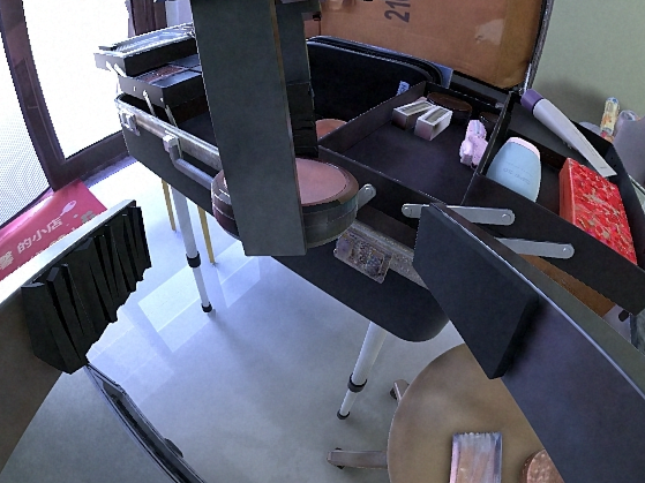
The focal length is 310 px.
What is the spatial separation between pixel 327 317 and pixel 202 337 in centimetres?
34.6

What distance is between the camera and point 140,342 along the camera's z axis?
0.733m

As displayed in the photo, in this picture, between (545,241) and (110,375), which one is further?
(110,375)

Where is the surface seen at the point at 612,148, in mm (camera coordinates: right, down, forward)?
(358, -100, 257)

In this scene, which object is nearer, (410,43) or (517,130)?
(517,130)

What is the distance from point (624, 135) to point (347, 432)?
138.1 centimetres

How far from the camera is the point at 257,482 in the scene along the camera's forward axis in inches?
21.46

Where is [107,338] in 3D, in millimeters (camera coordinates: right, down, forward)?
(-600, 292, 720)

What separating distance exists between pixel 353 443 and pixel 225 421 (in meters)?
0.300

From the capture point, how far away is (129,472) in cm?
22.5

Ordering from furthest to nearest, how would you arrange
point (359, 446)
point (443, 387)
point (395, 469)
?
point (359, 446) → point (443, 387) → point (395, 469)

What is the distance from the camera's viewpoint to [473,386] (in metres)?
0.354

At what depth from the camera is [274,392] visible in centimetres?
70.2

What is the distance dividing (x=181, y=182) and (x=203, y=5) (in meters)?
0.322

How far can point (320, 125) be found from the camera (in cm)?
47.4

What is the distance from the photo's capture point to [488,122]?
32.0 cm

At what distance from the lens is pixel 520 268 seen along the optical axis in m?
0.050
